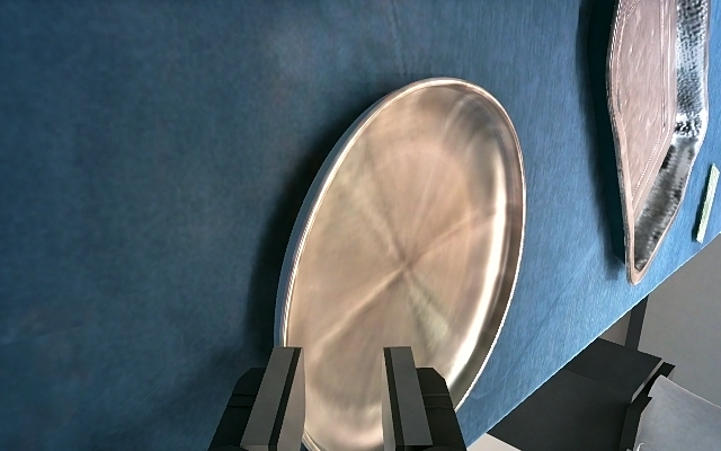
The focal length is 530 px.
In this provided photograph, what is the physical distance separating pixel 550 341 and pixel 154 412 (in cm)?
27.2

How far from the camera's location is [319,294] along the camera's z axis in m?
0.161

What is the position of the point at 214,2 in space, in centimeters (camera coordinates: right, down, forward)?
(-3.2, -4.9, 11.8)

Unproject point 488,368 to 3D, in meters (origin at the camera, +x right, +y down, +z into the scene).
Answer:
(0.066, 0.073, 0.273)

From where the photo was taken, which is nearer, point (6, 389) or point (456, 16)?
point (6, 389)

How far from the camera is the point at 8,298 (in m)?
0.099

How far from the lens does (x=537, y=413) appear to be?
679 mm

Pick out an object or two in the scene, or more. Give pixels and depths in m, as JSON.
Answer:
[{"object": "rectangular metal tray", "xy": [629, 45], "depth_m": 0.331}, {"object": "green packet", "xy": [701, 232], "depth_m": 0.679}]

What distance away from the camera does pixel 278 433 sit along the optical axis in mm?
97

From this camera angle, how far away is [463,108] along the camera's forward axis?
193 mm

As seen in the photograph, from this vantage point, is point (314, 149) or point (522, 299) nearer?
point (314, 149)

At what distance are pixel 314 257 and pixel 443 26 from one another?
3.65 inches

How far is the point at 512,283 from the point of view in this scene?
237 millimetres

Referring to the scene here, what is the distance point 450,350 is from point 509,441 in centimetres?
55.8

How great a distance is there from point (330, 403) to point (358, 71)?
0.105 meters

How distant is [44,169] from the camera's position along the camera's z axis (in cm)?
9.9

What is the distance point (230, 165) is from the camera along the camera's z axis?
0.426 ft

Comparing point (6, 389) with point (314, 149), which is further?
point (314, 149)
